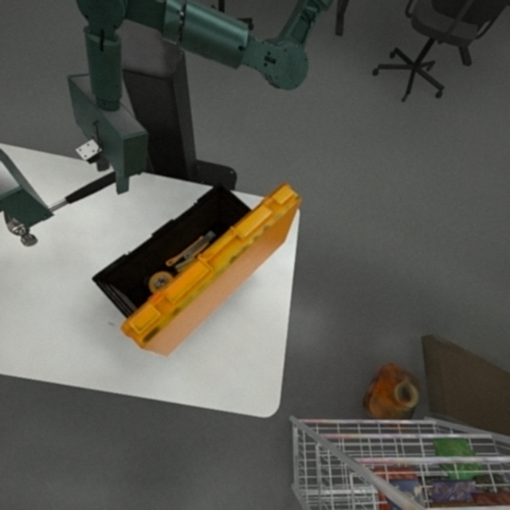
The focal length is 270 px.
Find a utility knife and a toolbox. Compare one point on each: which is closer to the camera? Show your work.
Utility knife: at (192, 249), depth ≈ 73.4 cm
Toolbox: at (125, 277), depth ≈ 62.2 cm
Compare the depths: 62.2 < 73.4
Answer: toolbox
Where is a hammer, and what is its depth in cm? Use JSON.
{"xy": [88, 190], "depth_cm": 58.2}
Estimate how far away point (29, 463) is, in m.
1.10
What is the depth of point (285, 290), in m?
0.74
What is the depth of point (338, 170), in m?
1.93
